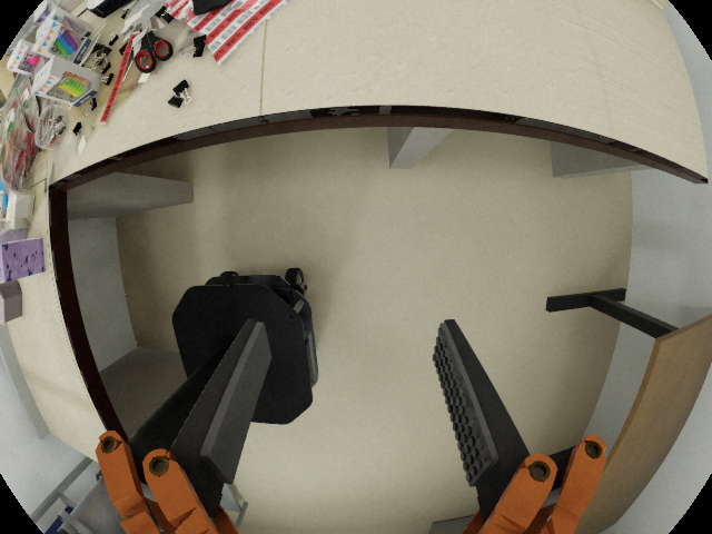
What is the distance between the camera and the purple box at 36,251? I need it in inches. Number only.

14.1

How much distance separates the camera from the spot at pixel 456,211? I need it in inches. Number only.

44.1

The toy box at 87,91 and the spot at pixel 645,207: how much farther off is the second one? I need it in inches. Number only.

26.2

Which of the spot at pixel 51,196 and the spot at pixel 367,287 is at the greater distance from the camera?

spot at pixel 367,287

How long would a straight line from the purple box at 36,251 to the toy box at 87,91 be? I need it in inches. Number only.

15.3

